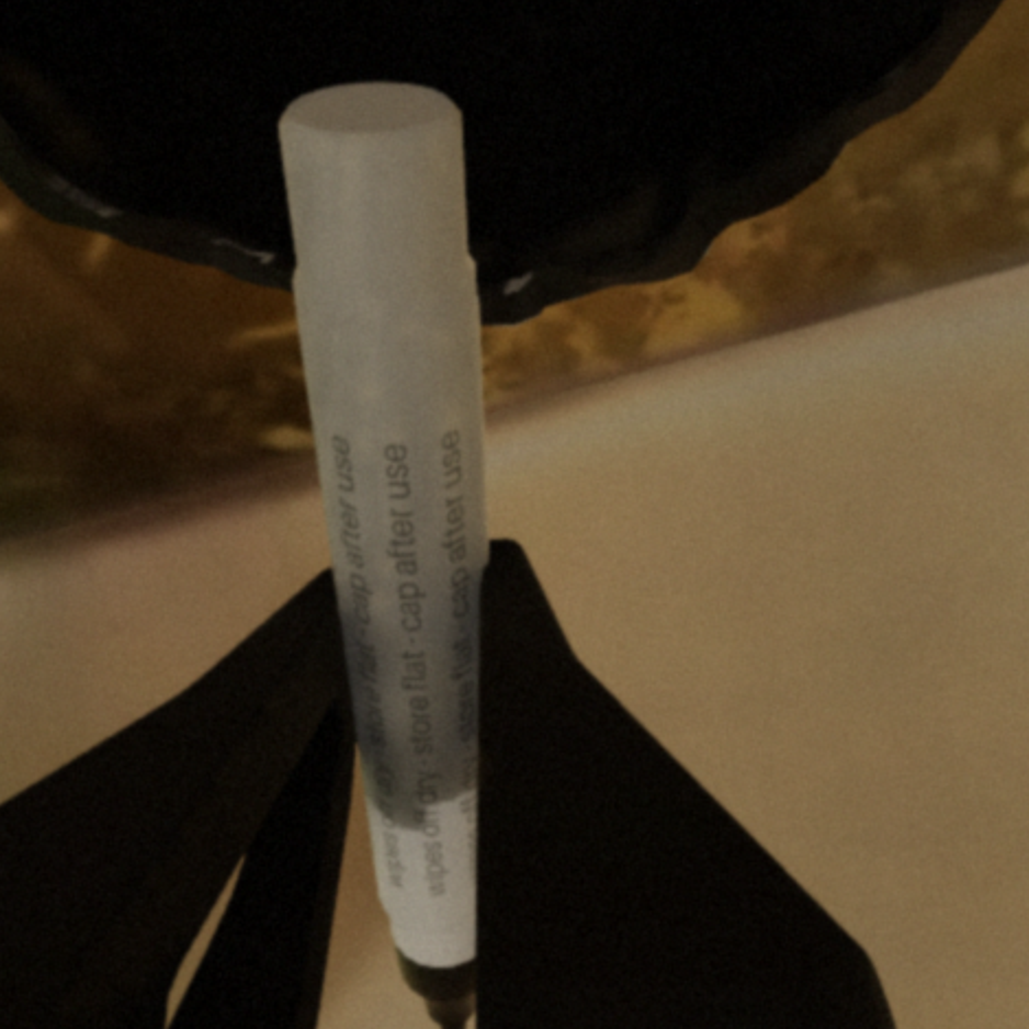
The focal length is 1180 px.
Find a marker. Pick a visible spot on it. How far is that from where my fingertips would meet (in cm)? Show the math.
Where the fingertips would meet: pixel (425, 599), depth ≈ 13.1 cm
Marker: pixel (411, 488), depth ≈ 10.4 cm
Ahead = object depth - fingertip depth = 10.4 - 13.1 = -2.7 cm
Right of the fingertips ≈ 0.2 cm
Down from the fingertips ≈ -1.2 cm
Straight-line distance = sqrt(ahead^2 + right^2 + down^2) = sqrt((-2.7)^2 + 0.2^2 + (-1.2)^2) = 3.0 cm
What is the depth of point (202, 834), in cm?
7.9
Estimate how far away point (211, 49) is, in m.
0.329
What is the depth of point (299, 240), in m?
0.094
